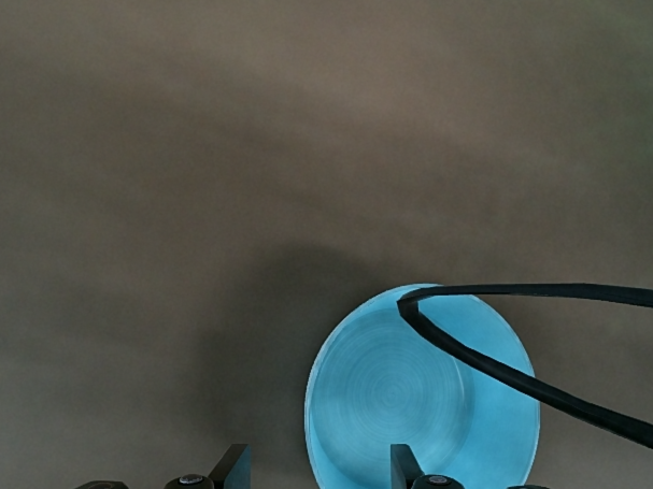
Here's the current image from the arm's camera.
> In this picture, how far from the camera is the point at (74, 281)?
a. 8.5 inches b. 17.8 inches
a
> Looking at this photo, what's the depth of the point at (101, 271)?
a. 15.5 inches b. 2.7 inches c. 4.9 inches d. 8.7 inches
d
> What is the depth value of the point at (389, 191)?
a. 25.5 inches b. 10.6 inches c. 6.8 inches d. 16.4 inches
b
> Estimate the distance that separates the point at (74, 281) and the point at (509, 195).
a. 2.5 inches b. 10.2 inches c. 1.2 inches d. 5.0 inches
b
> How far off is the point at (148, 369) from whoever took this picture?
a. 4.7 inches b. 16.1 inches c. 8.7 inches
c
> From the point at (443, 155), how far is the point at (602, 249)?
a. 16.1 inches b. 9.2 inches c. 5.2 inches d. 3.0 inches
c
> How far is it from the point at (101, 271) over to the point at (148, 369)?
a. 7.3 inches b. 2.1 inches c. 3.9 inches d. 1.2 inches
b
